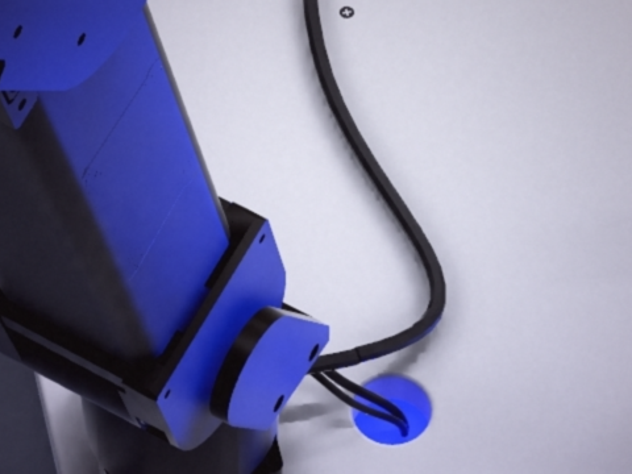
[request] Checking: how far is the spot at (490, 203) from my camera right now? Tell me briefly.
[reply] The depth is 43.7in.
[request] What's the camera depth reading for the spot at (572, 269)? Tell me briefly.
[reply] 43.1in, roughly.
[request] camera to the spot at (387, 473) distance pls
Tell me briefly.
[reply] It's about 41.5in away.
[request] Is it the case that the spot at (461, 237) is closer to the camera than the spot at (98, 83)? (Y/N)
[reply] N
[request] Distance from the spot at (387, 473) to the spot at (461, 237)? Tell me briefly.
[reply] That's roughly 3.6in.
